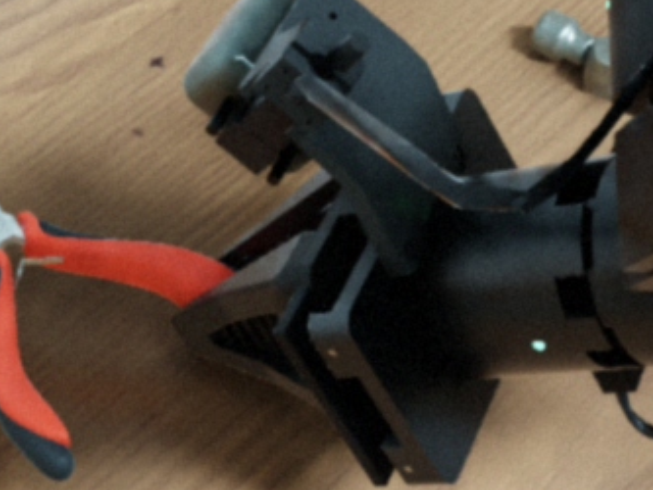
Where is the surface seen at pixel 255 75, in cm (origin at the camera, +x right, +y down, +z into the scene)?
(-1.8, -4.3, 46.1)

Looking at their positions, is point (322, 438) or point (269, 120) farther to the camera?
point (322, 438)

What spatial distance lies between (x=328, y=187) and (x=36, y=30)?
0.197 meters

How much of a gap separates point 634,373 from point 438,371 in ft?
0.172

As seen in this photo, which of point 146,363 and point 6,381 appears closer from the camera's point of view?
point 6,381

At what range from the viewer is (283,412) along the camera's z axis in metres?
0.576

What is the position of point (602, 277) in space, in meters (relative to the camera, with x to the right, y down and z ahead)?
(0.069, 0.008, 0.461)

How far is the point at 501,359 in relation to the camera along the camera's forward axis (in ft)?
1.612

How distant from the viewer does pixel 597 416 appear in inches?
23.26

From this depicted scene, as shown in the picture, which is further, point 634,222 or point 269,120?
point 269,120

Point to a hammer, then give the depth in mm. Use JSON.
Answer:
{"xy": [561, 36], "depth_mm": 688}

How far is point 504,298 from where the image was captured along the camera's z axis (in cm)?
47.8

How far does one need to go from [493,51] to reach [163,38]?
127mm

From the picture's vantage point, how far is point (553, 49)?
691mm

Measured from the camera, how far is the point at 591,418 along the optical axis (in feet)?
1.936

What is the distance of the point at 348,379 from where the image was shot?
50.4cm

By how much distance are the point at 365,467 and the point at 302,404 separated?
0.236ft

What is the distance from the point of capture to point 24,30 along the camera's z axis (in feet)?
2.227
